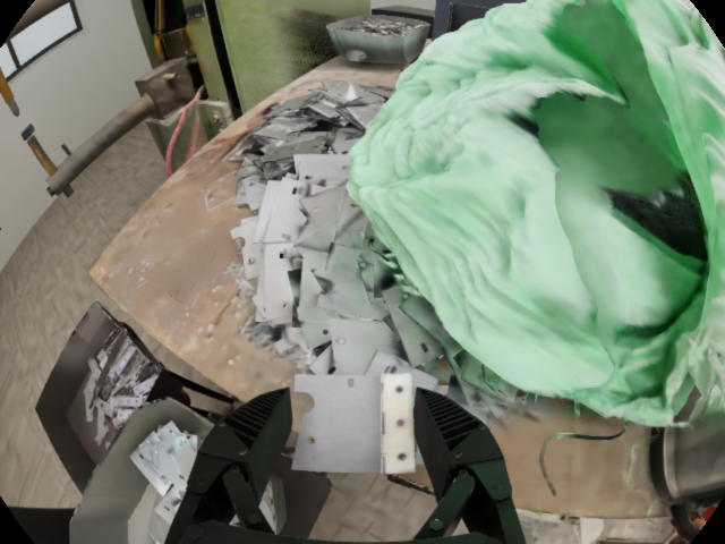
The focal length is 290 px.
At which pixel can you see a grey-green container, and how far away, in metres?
(375, 47), 0.525 metres

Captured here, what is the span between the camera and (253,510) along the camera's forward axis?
65 millimetres

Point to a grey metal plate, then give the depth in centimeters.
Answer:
(356, 427), 14.7 centimeters

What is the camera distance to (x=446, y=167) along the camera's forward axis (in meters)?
0.12

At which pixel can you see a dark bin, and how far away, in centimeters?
(79, 445), 26.9 centimeters

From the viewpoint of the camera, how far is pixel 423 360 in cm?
22.2

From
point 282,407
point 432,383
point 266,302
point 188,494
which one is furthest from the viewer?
point 266,302

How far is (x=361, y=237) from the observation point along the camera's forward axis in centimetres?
26.0

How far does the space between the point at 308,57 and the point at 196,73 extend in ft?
1.01

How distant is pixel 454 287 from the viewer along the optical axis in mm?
152

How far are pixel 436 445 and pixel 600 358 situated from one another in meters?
0.13

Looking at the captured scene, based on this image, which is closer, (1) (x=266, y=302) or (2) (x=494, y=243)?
(2) (x=494, y=243)

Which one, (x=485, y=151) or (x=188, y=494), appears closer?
(x=188, y=494)

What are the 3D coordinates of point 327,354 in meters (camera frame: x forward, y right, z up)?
(0.232, -0.028, -0.067)

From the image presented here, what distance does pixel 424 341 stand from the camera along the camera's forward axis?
228mm

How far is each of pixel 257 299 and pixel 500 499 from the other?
232mm

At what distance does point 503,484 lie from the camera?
7.3cm

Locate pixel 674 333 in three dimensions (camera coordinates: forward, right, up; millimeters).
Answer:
(106, 196, -39)

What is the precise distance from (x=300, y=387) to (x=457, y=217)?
0.12m

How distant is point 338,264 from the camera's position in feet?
0.81
